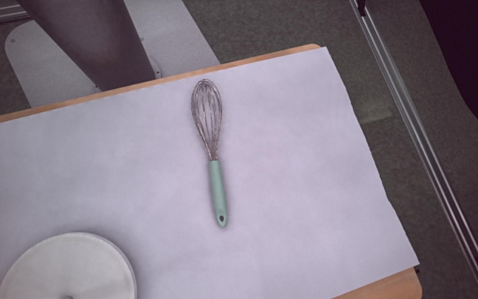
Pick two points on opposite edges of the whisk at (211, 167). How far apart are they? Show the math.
Actual size ≈ 27.5 cm
Edge pixels: (204, 79), (216, 218)
Size in the image = √((216 - 204)² + (218 - 79)²) = 140 px
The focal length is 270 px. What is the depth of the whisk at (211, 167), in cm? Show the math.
Distance from the camera = focal length × actual size / size in the image = 270 × 27.5 / 140 = 53.0 cm
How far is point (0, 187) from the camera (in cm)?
49.2
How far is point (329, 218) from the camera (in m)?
0.537
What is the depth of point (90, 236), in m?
0.445
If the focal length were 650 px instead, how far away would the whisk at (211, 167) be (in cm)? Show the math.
Distance from the camera = focal length × actual size / size in the image = 650 × 27.5 / 140 = 127.7 cm
